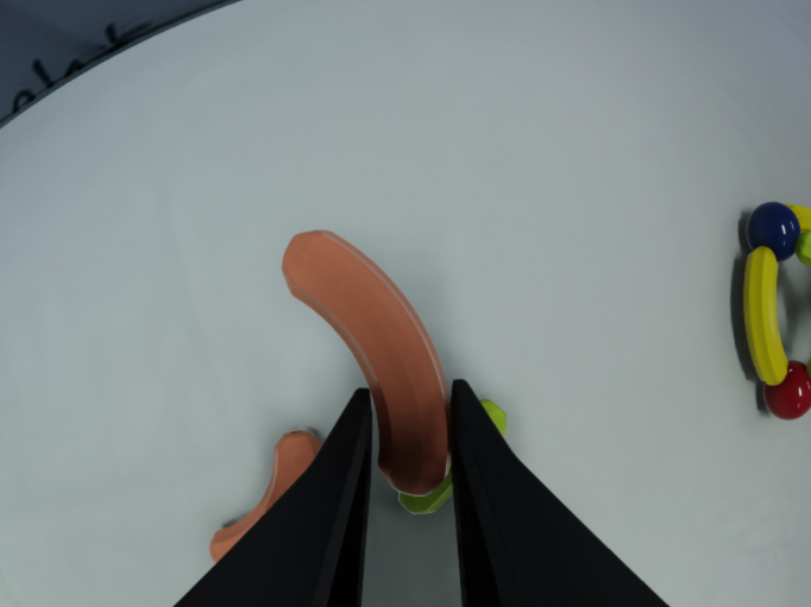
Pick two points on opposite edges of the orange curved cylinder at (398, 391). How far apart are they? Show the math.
Actual size ≈ 6.9 cm
Endpoints: (317, 230), (443, 479)
Size in the image = √((443 − 317)² + (479 − 230)²) = 279 px
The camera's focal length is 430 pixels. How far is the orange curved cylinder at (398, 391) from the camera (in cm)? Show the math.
Distance from the camera = focal length × actual size ÷ size in the image = 430 × 6.9 ÷ 279 = 10.6 cm
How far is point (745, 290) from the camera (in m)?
0.179
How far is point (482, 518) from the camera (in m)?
0.065
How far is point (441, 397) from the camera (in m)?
0.103
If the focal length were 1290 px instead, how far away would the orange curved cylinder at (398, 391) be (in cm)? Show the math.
Distance from the camera = focal length × actual size ÷ size in the image = 1290 × 6.9 ÷ 279 = 31.9 cm
